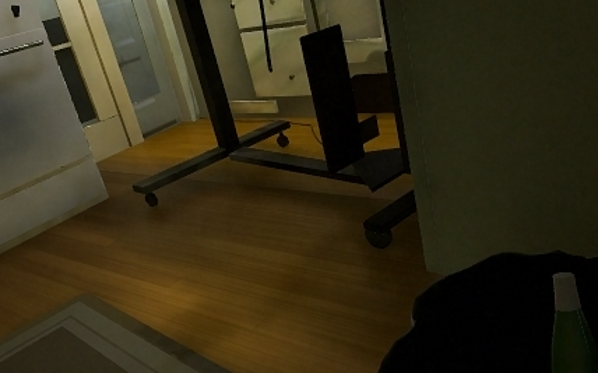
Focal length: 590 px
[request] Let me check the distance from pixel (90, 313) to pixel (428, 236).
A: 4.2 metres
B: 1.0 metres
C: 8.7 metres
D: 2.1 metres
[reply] B
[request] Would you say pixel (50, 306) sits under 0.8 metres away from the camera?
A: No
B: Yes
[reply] A
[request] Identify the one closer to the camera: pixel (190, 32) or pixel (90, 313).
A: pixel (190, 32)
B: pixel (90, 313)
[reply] B
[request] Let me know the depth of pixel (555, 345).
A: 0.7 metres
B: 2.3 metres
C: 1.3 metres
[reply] A
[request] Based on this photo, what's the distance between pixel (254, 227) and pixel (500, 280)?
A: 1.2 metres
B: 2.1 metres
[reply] A
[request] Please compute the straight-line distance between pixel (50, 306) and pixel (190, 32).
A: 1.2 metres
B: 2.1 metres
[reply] A
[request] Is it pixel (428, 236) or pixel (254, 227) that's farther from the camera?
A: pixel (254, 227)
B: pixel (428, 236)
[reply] A
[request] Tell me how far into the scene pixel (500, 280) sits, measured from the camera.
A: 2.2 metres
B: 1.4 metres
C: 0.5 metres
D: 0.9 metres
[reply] D
